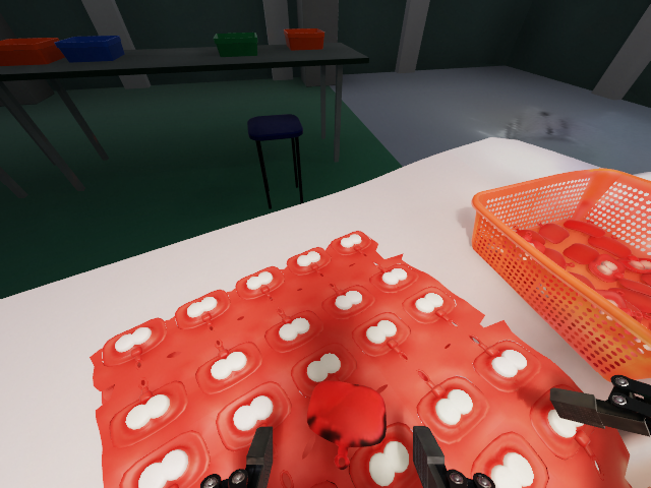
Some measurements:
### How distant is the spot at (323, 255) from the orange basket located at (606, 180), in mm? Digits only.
504

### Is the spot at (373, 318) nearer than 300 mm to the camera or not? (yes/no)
Yes.

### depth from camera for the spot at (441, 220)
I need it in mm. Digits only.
469

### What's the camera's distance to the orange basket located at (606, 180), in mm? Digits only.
423

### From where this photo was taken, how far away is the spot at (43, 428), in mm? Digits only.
247

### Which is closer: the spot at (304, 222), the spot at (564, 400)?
spot at (564, 400)

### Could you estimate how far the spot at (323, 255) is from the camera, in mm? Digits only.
296

